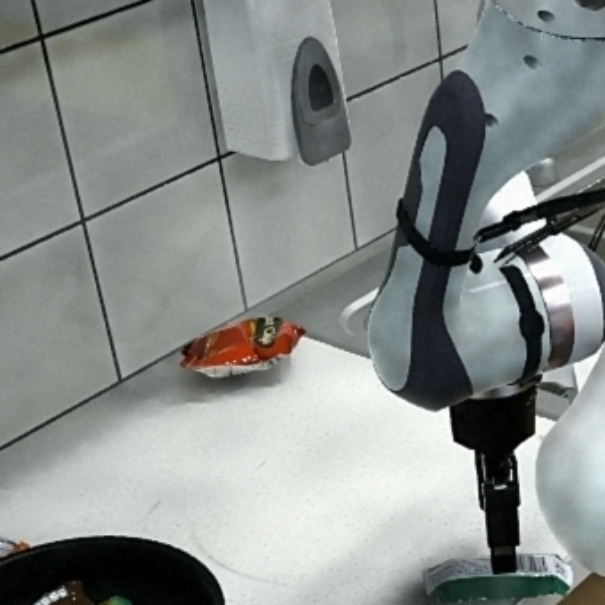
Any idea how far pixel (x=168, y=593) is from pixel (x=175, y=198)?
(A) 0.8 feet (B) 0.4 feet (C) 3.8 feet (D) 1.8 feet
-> D
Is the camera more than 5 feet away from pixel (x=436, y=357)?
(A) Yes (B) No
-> B
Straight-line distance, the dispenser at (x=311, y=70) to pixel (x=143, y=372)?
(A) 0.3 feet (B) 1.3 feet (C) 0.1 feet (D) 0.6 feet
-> B
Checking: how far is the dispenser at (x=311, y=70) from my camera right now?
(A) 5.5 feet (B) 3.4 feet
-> A
